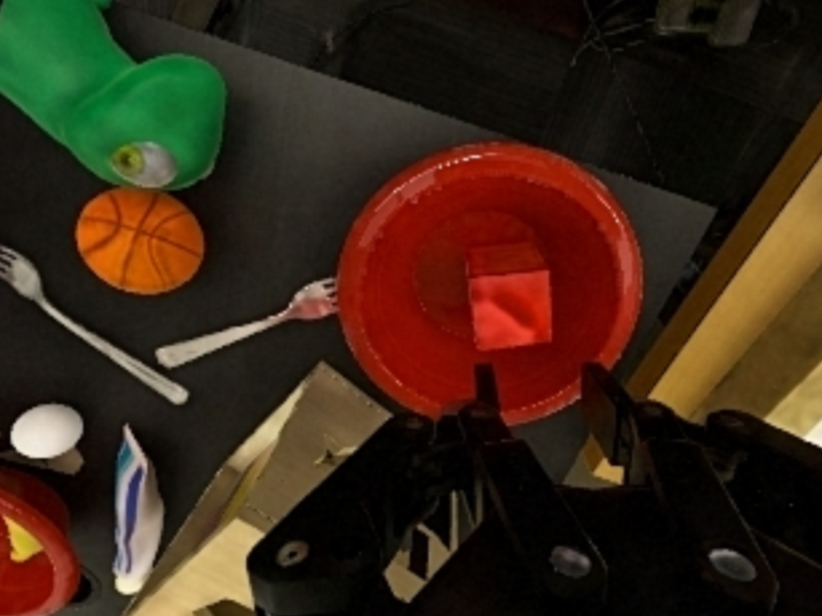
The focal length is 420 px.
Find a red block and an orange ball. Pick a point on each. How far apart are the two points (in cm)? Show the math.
Red block: pixel (515, 306), depth ~ 24.8 cm
Orange ball: pixel (143, 223), depth ~ 22.8 cm
Gap across the image ~ 20.8 cm
Depth gap = 24.8 - 22.8 = 2.0 cm
Straight-line distance = sqrt(gap across the image**2 + depth gap**2) = sqrt(20.8**2 + 2.0**2) = 20.9 cm
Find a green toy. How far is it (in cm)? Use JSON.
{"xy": [62, 73], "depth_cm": 19.8}
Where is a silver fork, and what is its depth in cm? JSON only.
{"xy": [172, 354], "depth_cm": 31.8}
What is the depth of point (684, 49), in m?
0.853
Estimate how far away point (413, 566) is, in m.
0.249
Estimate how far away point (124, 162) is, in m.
0.201
